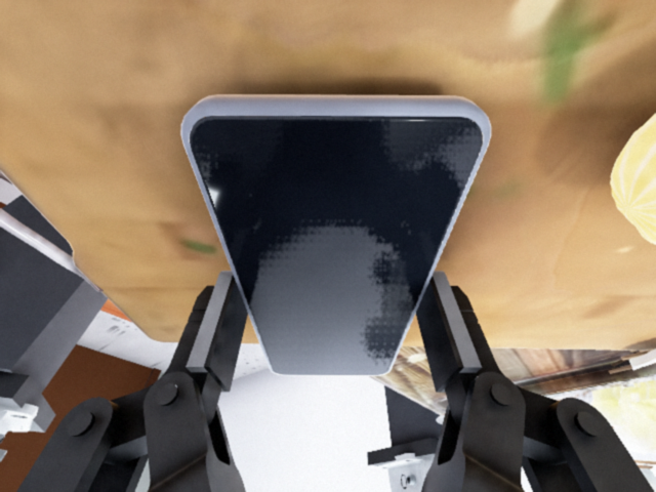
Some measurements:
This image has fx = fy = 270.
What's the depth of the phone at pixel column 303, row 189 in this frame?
About 0.068 m.

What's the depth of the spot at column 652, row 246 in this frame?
About 0.112 m.

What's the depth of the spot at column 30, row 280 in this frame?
About 0.347 m.

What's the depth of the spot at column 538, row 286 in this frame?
About 0.132 m.

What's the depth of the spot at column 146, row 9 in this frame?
About 0.062 m.

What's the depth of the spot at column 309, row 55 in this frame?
About 0.067 m.

